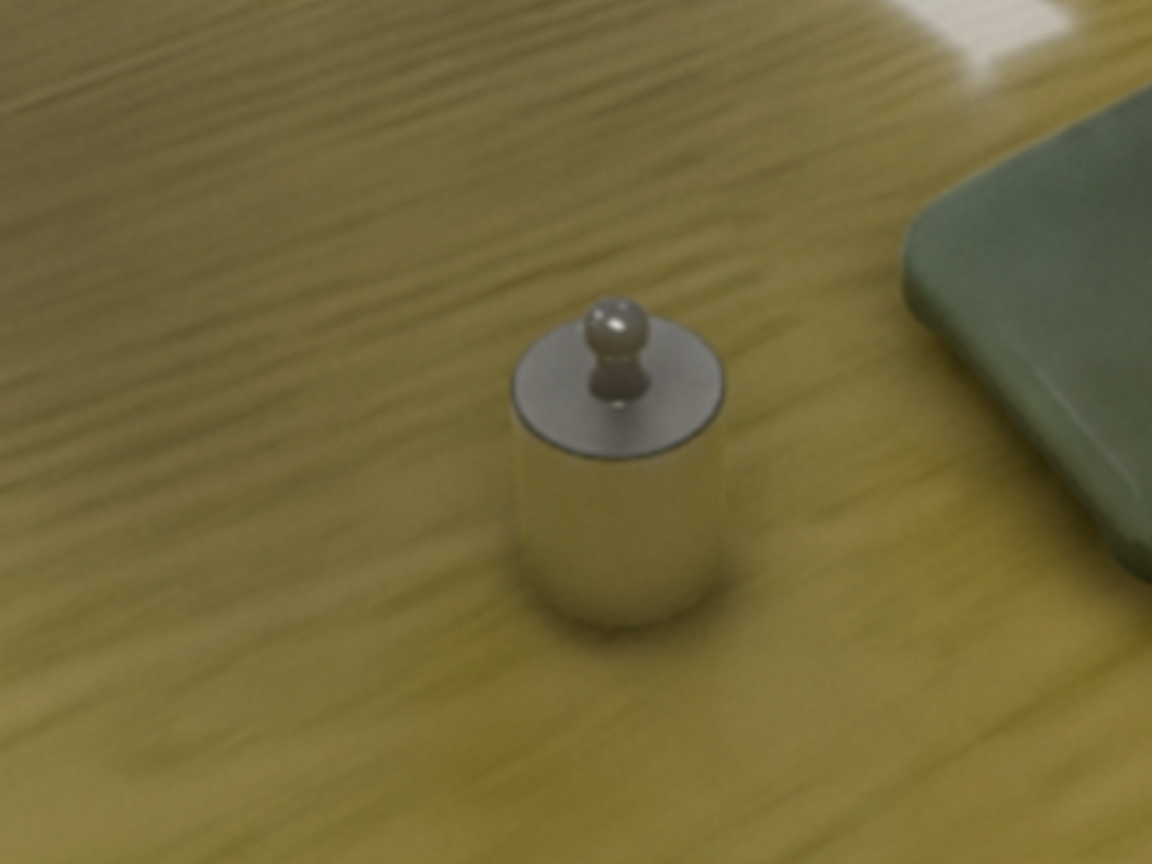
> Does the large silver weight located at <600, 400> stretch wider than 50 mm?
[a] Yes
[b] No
[b] No
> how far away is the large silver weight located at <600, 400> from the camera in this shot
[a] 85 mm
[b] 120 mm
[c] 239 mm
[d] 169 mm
[c] 239 mm
